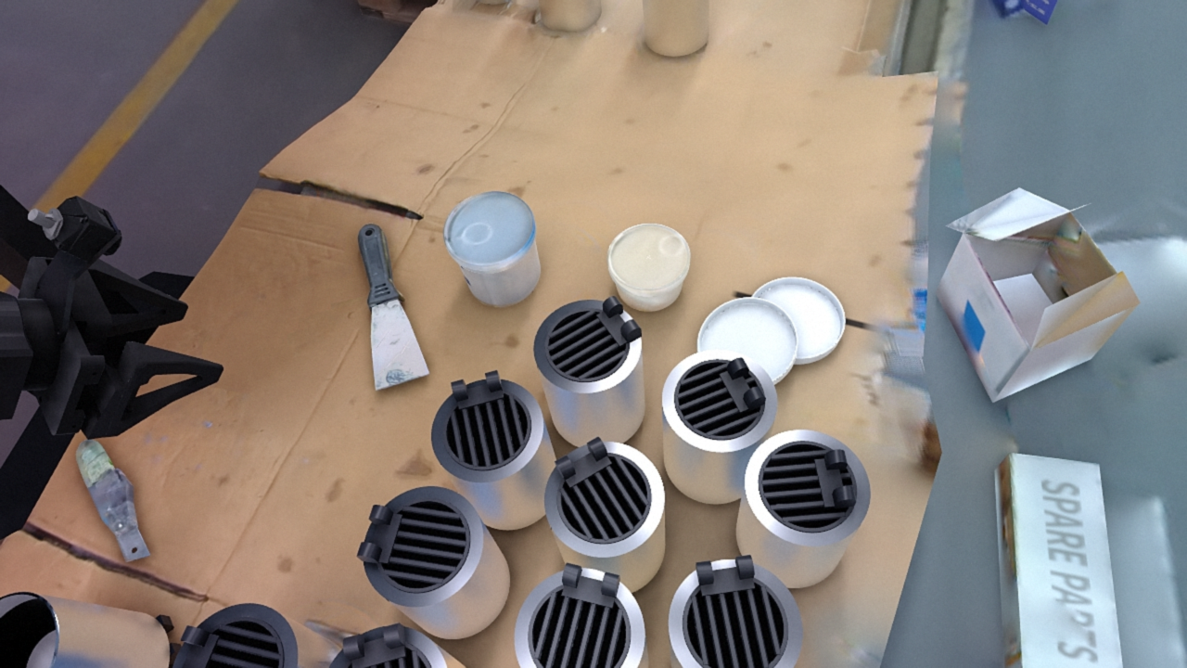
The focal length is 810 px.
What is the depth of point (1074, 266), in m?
0.76
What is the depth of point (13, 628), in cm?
57.7
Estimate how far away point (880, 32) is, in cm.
103.0
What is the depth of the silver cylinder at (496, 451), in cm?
58.9
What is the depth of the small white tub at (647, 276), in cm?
76.4
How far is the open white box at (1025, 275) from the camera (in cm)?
75.7
